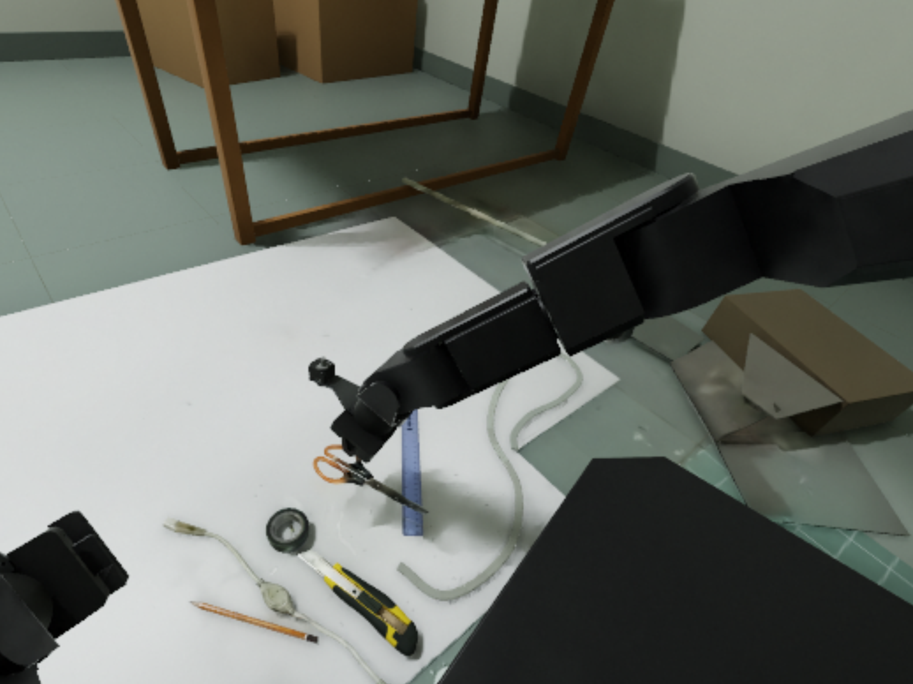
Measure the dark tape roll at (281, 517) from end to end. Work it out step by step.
True span ≈ 6.2 cm
Edges: (288, 507), (288, 553)
Span in the image = 553 - 507 = 46 px
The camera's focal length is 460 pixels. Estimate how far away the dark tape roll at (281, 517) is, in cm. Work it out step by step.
Depth = focal length · true span / span in the image = 460 · 6.2 / 46 = 62.0 cm
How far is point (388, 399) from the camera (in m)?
0.517
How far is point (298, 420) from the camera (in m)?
0.799
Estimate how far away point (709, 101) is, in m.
1.637
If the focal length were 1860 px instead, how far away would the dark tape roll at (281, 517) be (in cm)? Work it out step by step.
Depth = focal length · true span / span in the image = 1860 · 6.2 / 46 = 250.7 cm
